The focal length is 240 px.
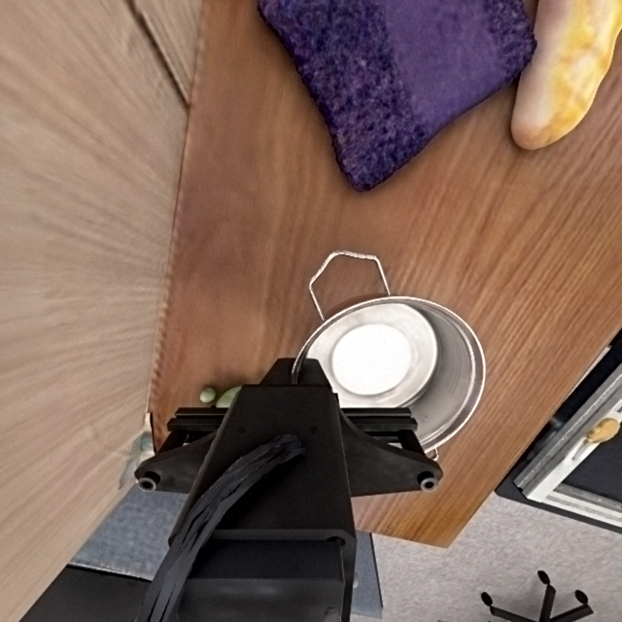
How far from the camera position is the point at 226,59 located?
134mm

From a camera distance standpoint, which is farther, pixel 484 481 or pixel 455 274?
pixel 484 481

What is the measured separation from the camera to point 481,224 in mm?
162

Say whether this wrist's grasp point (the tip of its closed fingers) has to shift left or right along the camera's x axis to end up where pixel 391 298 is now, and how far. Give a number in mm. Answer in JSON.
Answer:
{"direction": "right", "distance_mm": 43}

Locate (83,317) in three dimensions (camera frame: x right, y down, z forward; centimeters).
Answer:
(-10.7, 0.3, 11.4)

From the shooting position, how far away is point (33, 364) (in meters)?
0.097

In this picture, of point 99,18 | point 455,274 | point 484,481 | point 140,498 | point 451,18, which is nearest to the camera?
point 99,18

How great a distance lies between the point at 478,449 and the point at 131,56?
349 millimetres

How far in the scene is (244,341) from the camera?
188 mm

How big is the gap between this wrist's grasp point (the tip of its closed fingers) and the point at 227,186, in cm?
12.3

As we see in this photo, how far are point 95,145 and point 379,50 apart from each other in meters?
0.138

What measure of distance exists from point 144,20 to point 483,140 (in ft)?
0.591

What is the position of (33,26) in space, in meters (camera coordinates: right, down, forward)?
(-0.077, -0.079, 0.067)

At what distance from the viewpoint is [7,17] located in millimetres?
62

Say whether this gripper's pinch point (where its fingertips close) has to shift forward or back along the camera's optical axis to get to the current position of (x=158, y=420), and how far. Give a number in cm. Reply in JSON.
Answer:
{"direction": "forward", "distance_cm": 6.9}

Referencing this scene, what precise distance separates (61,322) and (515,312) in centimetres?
27.2

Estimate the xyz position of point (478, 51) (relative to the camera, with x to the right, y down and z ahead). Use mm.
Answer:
(84, -130, 122)

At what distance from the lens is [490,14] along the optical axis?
11.8cm

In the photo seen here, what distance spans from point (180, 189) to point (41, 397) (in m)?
0.130

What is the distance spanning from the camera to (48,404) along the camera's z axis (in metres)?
0.109

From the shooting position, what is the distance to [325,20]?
118mm

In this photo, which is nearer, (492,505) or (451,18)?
(451,18)

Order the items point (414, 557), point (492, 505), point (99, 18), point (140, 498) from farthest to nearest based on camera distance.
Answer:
point (414, 557) → point (492, 505) → point (140, 498) → point (99, 18)

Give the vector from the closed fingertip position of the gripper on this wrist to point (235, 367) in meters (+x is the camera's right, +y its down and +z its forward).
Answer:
(-0.054, 0.011, 0.053)

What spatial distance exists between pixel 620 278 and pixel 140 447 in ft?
1.341

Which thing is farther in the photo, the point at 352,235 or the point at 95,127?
the point at 352,235

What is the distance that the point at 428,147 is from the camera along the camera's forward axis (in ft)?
0.484
